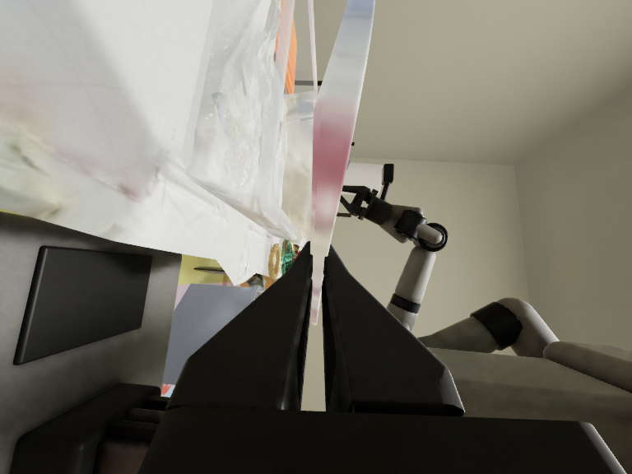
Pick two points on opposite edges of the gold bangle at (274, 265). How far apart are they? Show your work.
Actual size ~ 10.0 cm
Endpoints: (273, 279), (276, 243)
Size in pixels = sqrt((276 - 273)**2 + (279 - 243)**2) = 36 px
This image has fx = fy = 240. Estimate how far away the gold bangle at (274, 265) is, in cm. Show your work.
Distance = focal length * actual size / size in pixels = 240 * 10.0 / 36 = 66.7 cm
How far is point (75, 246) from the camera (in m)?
0.360
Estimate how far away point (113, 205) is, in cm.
17.8
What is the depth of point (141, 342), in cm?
50.4
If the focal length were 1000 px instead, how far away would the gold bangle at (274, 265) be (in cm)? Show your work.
Distance = focal length * actual size / size in pixels = 1000 * 10.0 / 36 = 277.8 cm
